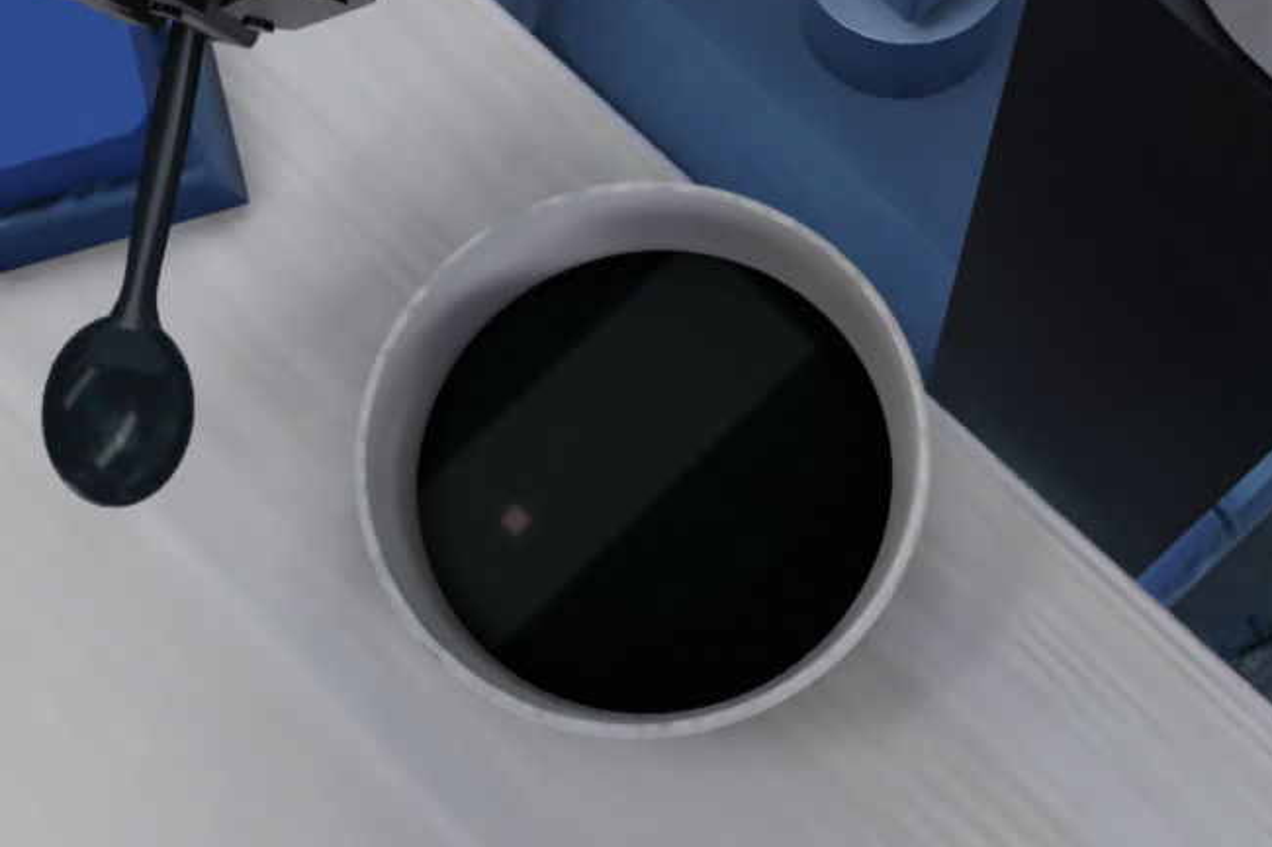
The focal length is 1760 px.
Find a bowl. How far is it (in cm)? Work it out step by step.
Location: (591, 534)
Edges: (354, 458), (931, 458)
Size in the image = 931 − 354 = 577 px
Actual size ≈ 12.0 cm
Distance = focal length × actual size / size in the image = 1760 × 12.0 / 577 = 36.6 cm
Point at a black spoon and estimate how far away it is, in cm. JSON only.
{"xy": [90, 411], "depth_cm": 33.4}
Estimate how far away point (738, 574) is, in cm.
37.8
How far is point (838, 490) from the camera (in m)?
0.38
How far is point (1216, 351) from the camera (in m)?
0.58
